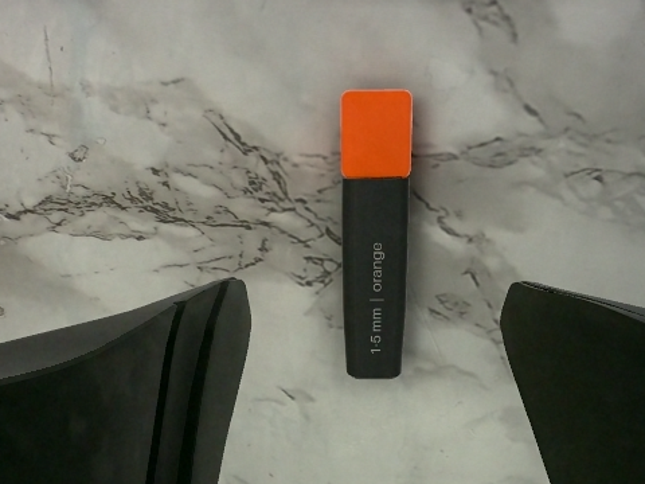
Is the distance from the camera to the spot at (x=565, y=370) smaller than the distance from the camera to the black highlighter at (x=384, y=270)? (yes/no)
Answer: yes
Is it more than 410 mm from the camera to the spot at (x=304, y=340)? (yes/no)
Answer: no
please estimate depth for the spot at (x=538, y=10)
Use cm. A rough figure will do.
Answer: 17 cm
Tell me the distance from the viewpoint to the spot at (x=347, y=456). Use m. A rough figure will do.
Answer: 0.21 m
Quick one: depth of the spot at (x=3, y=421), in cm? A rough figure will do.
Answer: 3 cm
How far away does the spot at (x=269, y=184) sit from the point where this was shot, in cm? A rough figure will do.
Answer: 18 cm
